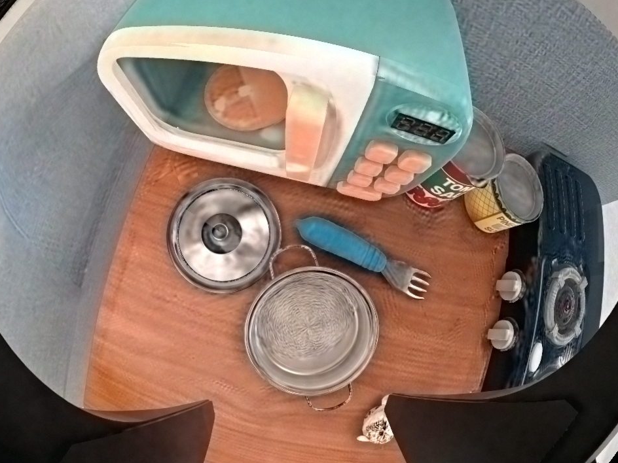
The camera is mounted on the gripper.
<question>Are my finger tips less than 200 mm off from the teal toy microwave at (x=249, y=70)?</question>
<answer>yes</answer>
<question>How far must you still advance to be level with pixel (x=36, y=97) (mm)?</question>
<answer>132 mm ahead.</answer>
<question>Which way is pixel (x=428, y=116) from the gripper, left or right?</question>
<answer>Right for pixel (x=428, y=116).</answer>
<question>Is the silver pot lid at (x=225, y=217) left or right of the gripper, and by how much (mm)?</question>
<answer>Roughly 53 mm to the left.</answer>
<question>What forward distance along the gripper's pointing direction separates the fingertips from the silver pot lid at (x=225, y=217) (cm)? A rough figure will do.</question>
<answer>Approximately 15 cm.</answer>
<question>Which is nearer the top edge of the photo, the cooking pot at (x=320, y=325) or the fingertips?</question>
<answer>The cooking pot at (x=320, y=325) is closer to the top edge than the fingertips.</answer>
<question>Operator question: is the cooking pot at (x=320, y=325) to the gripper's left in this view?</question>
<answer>no</answer>
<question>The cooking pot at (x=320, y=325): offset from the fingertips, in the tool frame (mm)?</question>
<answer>It's 26 mm to the right, 35 mm down and 117 mm forward in the gripper's frame.</answer>
